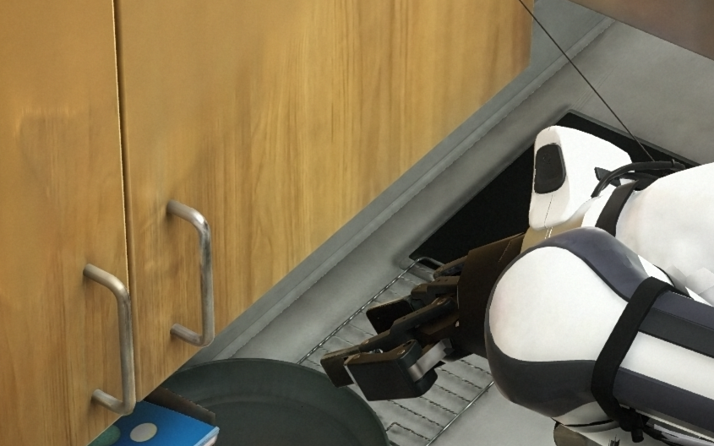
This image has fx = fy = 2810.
[request] The wire cooling rack at 444,429 or the spot at 550,115: which one is farther away from the camera?
[reply] the spot at 550,115
[request] The spot at 296,318 or the spot at 178,263: which one is farther away from the camera?
[reply] the spot at 296,318
[request] The spot at 656,436 or the spot at 564,66: which one is farther away from the camera?
[reply] the spot at 564,66
[request] Length of the straight line joining the spot at 178,263 and the wire cooling rack at 444,429?
[reply] 0.75 m
